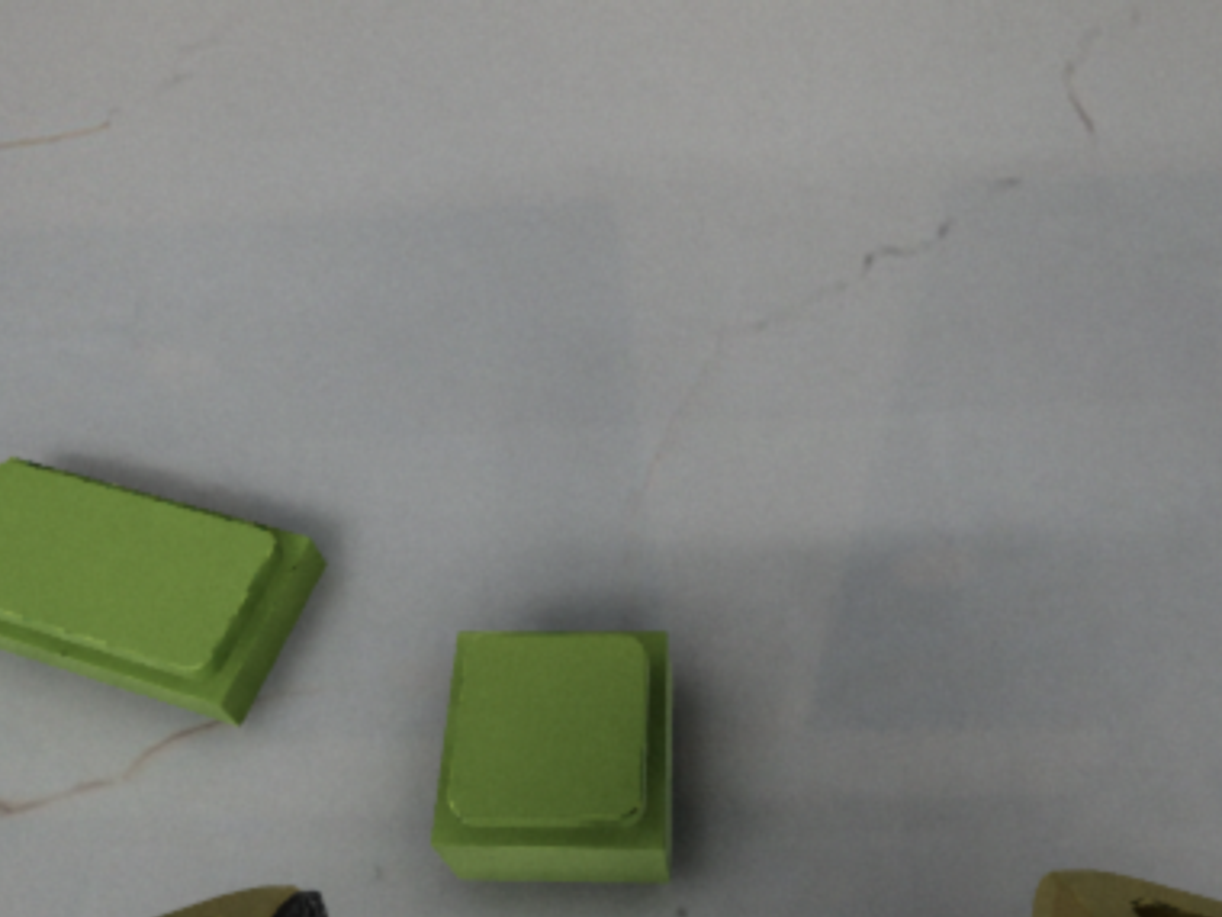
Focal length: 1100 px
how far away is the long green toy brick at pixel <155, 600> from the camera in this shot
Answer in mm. 179 millimetres
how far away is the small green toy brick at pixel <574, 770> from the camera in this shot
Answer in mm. 148 millimetres
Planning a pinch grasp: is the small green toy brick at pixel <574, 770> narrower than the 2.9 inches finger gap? Yes
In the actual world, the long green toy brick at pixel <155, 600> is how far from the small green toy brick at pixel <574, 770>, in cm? 7.9 centimetres
